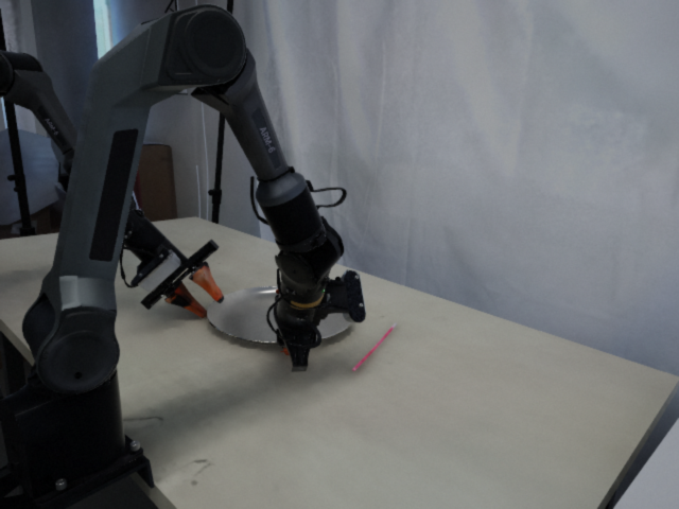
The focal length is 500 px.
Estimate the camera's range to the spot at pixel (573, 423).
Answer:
0.641 m
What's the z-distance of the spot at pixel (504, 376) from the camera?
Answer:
0.748 m
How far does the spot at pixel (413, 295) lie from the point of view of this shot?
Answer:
1.067 m
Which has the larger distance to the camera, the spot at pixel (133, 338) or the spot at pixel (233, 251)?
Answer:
the spot at pixel (233, 251)
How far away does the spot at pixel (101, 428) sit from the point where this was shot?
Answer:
0.454 m
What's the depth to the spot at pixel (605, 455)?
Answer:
0.582 m
